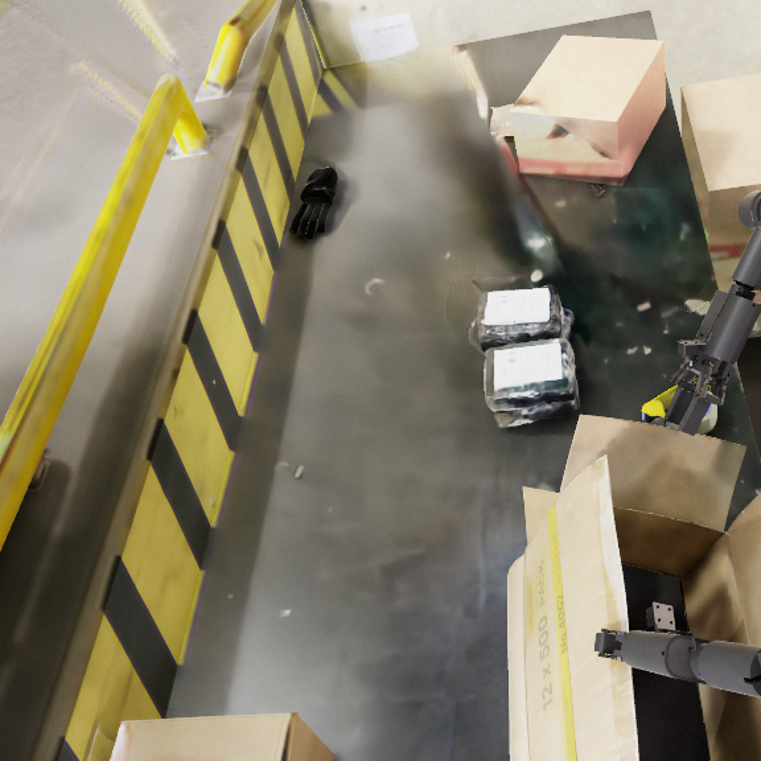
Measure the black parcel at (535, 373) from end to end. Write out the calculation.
True size ≈ 19.0 cm
Opposite edges: (483, 380), (574, 368)
Apparent size = sqrt((574 - 483)^2 + (380 - 368)^2) = 92 px
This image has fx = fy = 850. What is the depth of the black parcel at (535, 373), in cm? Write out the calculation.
Depth = focal length * true size / apparent size = 850 * 19.0 / 92 = 175.5 cm
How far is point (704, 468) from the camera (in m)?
1.364
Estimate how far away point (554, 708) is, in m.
1.179
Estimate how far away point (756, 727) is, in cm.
119.5
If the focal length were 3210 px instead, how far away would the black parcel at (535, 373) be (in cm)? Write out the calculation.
Depth = focal length * true size / apparent size = 3210 * 19.0 / 92 = 662.9 cm
